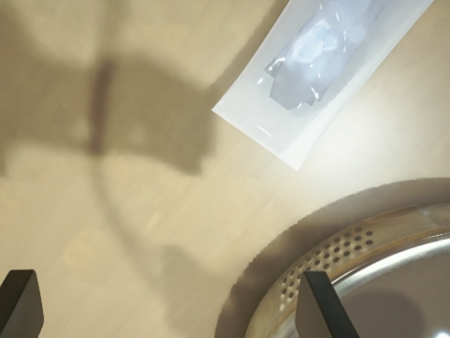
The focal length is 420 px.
<question>What left/right and up/down correction puts the long white package seen at (x=290, y=73) dead ahead of the jaws? Tell me briefly.</question>
<answer>Approximately 4.6 cm to the right and 5.9 cm up.</answer>
<question>Determine the left-right offset of the point at (x=100, y=14) from the fingertips. Tell me briefly.</question>
<answer>Best guess: 2.8 cm to the left.</answer>
<question>Would a 10 cm advance of the TCP along its approach vector fall short of the long white package seen at (x=290, y=73)? (Y/N)</question>
<answer>N.</answer>
